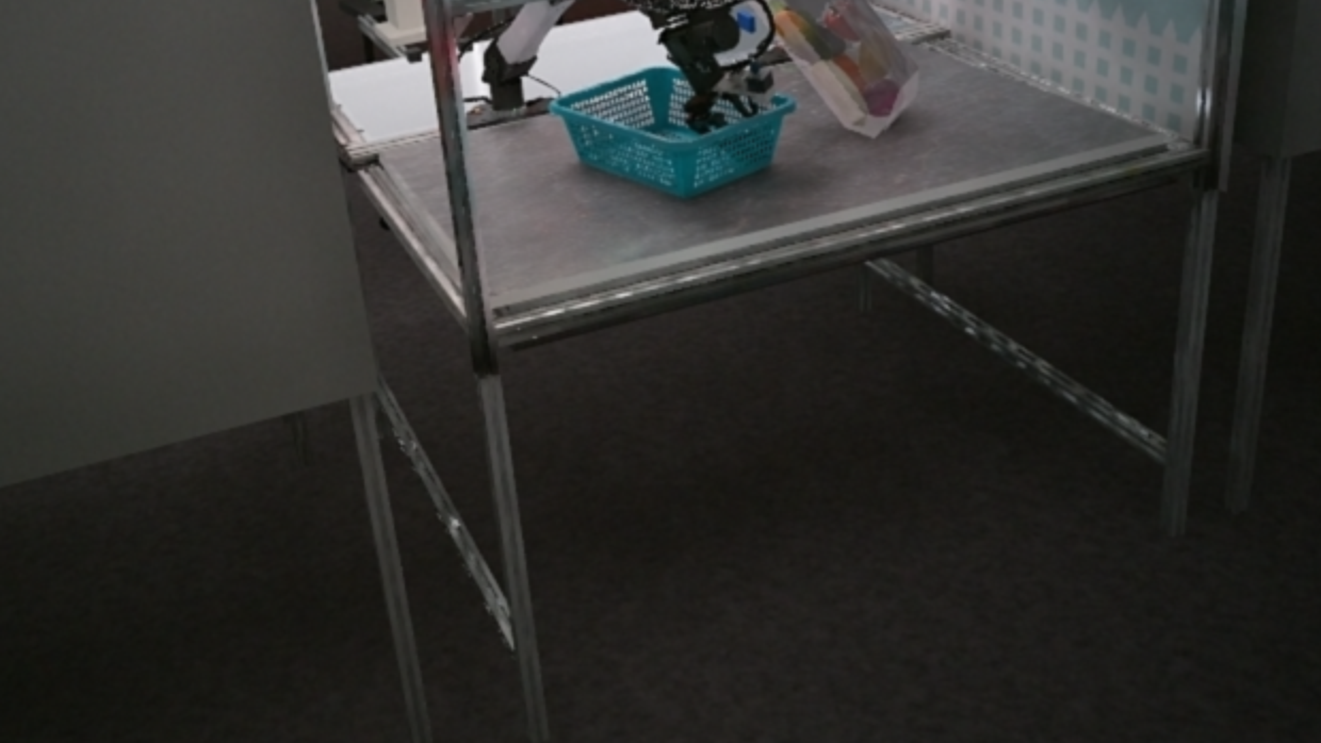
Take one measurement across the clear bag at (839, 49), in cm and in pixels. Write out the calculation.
Real span ≈ 15.9 cm
Edges: (805, 76), (879, 19)
Span in pixels = sqrt((879 - 805)^2 + (76 - 19)^2) = 93 px
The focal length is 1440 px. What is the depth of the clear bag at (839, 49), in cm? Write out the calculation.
Distance = focal length * real span / span in pixels = 1440 * 15.9 / 93 = 246.2 cm
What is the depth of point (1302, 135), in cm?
227.8
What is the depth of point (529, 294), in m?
2.014
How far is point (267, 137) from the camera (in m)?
1.756
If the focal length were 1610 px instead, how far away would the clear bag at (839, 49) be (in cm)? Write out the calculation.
Distance = focal length * real span / span in pixels = 1610 * 15.9 / 93 = 275.3 cm
